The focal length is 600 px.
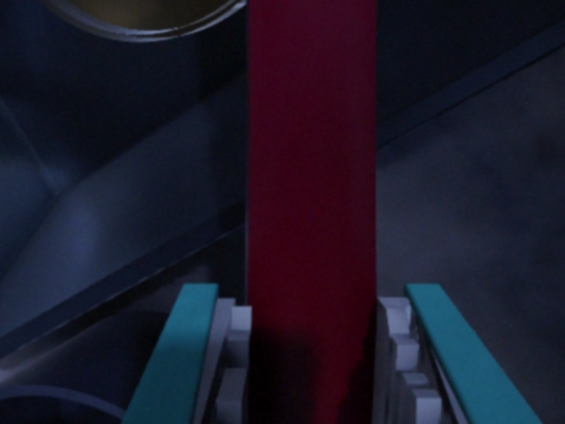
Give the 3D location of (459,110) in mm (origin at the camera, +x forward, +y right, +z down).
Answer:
(160, 47, -27)

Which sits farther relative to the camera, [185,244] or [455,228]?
[455,228]

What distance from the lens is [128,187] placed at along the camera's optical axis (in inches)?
6.43

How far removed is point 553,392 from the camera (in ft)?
0.578

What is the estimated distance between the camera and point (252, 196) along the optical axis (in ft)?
0.207

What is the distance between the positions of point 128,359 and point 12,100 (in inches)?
3.60

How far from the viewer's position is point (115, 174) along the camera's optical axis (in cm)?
17.6

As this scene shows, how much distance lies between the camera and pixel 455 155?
0.164 meters

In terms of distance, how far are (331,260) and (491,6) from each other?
7.6 centimetres

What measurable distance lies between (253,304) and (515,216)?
0.119m

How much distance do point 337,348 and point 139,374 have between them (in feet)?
0.347

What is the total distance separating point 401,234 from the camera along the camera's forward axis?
6.86 inches

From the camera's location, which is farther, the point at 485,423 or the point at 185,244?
the point at 185,244

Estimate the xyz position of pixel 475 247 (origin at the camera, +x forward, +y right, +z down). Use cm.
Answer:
(17.0, 5.4, 1.0)

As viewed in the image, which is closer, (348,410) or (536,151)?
(348,410)

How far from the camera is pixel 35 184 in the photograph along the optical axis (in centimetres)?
19.0

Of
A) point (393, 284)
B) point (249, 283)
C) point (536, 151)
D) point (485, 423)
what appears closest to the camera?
point (485, 423)

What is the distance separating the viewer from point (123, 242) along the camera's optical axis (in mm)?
143

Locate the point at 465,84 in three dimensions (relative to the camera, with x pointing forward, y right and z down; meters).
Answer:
(0.105, 0.032, -0.023)

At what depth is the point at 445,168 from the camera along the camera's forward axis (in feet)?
0.543

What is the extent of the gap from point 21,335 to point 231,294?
0.067m

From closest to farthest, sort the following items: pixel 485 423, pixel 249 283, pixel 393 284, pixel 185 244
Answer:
pixel 485 423, pixel 249 283, pixel 185 244, pixel 393 284

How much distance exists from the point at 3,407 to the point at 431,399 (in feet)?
0.569
